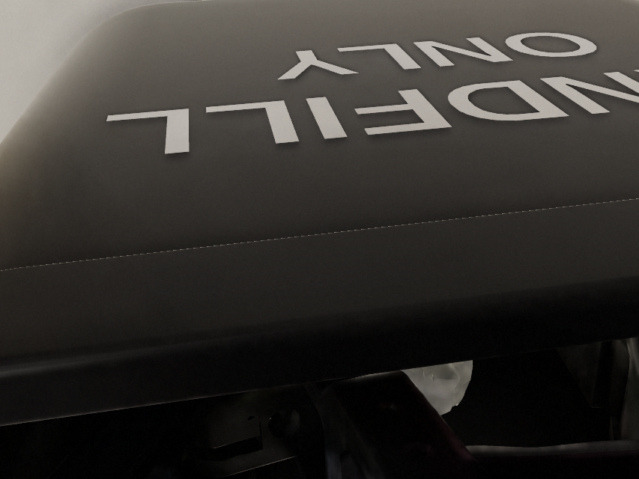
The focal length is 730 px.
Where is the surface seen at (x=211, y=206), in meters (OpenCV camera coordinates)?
(-0.012, -0.004, 0.080)

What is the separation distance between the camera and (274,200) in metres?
0.081

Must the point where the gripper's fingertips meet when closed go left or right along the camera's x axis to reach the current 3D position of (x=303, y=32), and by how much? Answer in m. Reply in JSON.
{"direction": "left", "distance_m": 0.032}

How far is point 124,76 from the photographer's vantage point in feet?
0.416

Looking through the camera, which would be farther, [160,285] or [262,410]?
[262,410]

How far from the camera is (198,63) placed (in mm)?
133

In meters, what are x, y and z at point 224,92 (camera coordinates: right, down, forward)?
(-0.015, -0.024, 0.117)

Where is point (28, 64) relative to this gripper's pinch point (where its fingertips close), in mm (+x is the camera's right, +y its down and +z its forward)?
(-109, -56, 30)

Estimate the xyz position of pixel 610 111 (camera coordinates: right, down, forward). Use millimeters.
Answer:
(41, -18, 103)

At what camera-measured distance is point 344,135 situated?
0.097 metres

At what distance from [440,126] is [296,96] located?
26mm

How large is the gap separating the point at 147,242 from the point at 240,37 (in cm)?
8.6

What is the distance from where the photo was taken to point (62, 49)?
0.200m

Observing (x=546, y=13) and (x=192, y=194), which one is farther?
(x=546, y=13)

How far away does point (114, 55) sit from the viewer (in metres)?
0.141

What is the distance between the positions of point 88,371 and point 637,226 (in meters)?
0.048

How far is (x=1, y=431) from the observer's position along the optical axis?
0.461ft

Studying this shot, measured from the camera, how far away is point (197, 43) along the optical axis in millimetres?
146

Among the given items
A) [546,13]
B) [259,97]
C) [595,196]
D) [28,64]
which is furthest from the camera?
[28,64]

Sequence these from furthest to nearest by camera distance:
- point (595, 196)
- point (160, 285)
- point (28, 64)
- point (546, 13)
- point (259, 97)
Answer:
point (28, 64) → point (546, 13) → point (259, 97) → point (595, 196) → point (160, 285)

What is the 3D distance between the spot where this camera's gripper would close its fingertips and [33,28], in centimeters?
12.7

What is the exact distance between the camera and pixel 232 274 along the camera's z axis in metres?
0.060

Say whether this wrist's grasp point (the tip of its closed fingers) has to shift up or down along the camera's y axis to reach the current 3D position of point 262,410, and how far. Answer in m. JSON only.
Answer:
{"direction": "down", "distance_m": 0.019}

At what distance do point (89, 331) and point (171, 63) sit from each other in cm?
8.9

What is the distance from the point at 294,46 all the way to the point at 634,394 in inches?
3.42

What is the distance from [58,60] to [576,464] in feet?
0.556

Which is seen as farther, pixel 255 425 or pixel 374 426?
pixel 255 425
